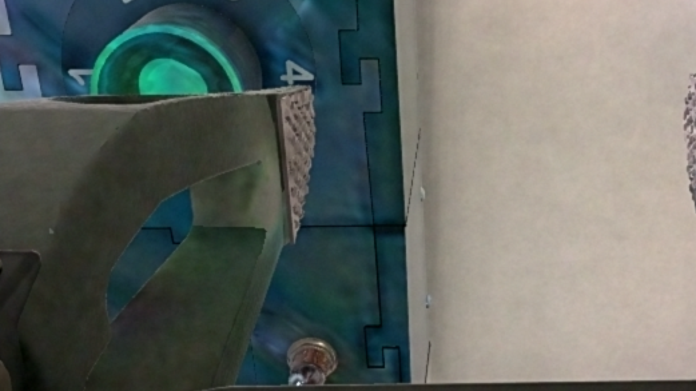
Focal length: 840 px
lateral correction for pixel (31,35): 131 millimetres left
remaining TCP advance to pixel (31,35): 97 millimetres
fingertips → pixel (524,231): 215 millimetres
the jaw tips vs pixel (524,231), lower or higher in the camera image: higher
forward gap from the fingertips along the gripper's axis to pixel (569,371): 173 millimetres
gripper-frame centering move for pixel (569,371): 41 millimetres right; 197 millimetres down
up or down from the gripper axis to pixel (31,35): down
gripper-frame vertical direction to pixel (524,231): down
